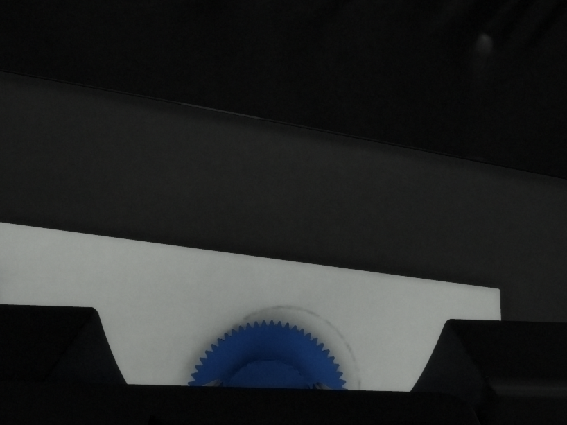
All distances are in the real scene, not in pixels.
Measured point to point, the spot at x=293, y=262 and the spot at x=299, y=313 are 2.2cm apart.
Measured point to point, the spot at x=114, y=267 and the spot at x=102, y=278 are 0.7cm apart.
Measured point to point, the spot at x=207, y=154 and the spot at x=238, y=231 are 4.4cm apart.
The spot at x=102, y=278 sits 18.3cm from the camera.
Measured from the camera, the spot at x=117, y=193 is 20.2cm away.
